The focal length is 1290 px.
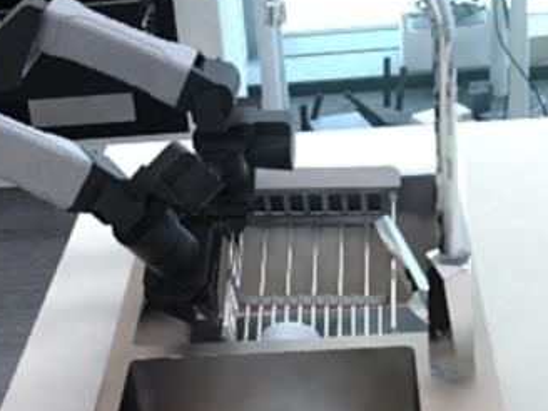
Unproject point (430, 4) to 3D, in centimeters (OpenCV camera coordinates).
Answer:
(13.8, -17.8, 114.8)

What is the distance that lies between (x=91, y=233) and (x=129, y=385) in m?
0.343

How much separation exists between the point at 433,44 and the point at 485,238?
45.8cm

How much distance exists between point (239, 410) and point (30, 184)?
0.360 meters

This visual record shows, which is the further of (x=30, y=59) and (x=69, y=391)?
(x=30, y=59)

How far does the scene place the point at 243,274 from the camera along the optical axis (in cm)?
181.2

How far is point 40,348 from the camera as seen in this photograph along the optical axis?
143.0 centimetres

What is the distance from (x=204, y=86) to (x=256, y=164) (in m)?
0.116

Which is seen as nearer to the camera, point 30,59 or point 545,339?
point 545,339

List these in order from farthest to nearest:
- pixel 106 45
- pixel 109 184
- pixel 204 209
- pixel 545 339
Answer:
pixel 204 209 > pixel 106 45 > pixel 545 339 > pixel 109 184

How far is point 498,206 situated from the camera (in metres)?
1.638

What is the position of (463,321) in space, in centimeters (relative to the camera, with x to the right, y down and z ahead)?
(18.7, 11.5, 128.0)

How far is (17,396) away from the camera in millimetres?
1349

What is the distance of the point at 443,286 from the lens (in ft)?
4.140

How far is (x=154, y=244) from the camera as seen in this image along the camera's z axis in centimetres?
133.0

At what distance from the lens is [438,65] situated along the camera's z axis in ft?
3.838

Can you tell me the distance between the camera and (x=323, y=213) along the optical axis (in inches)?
68.64
